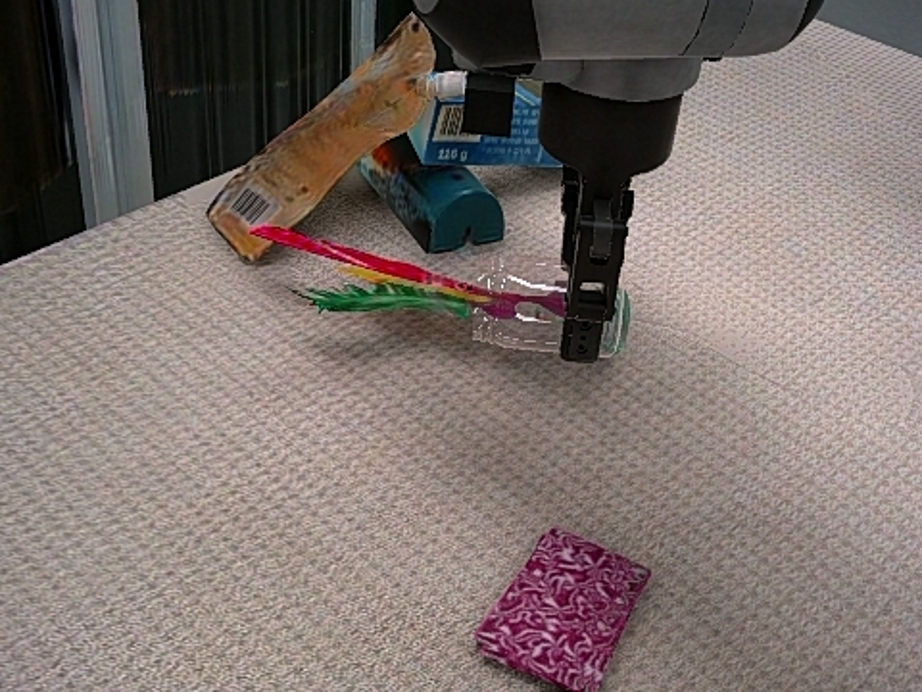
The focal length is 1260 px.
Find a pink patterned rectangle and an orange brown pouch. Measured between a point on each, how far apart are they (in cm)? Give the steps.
Pink patterned rectangle: at (592, 594), depth ~ 61.9 cm
Orange brown pouch: at (296, 166), depth ~ 83.5 cm
Gap across the image ~ 30.0 cm
Depth gap = 83.5 - 61.9 = 21.6 cm
Distance = sqrt(gap across the image**2 + depth gap**2) = sqrt(30.0**2 + 21.6**2) = 37.0 cm
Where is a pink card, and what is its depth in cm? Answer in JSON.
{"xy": [600, 667], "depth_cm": 58.7}
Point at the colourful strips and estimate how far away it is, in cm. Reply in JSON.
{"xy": [454, 296], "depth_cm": 76.4}
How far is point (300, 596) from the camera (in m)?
0.611
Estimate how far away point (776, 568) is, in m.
0.656
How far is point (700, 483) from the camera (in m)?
0.701
